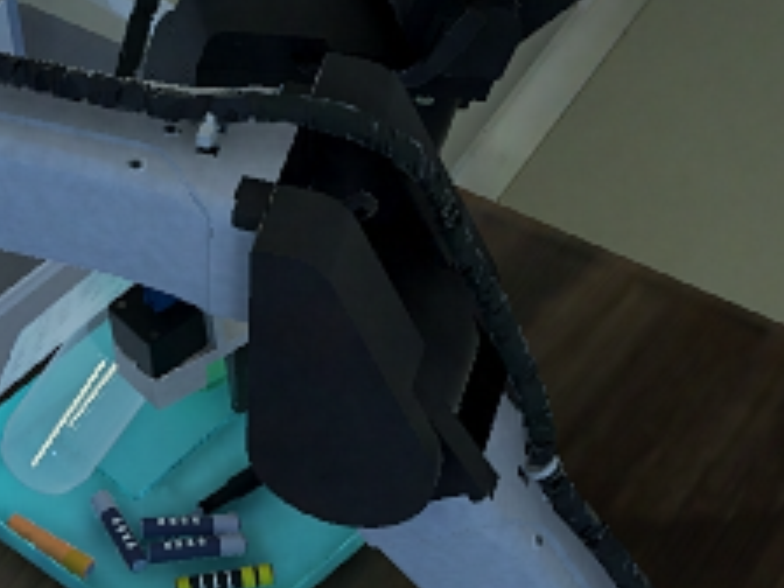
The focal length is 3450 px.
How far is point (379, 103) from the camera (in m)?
1.089
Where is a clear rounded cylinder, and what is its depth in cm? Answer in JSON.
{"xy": [85, 386], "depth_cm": 153.0}
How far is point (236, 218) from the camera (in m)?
1.055
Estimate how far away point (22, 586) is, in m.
1.520
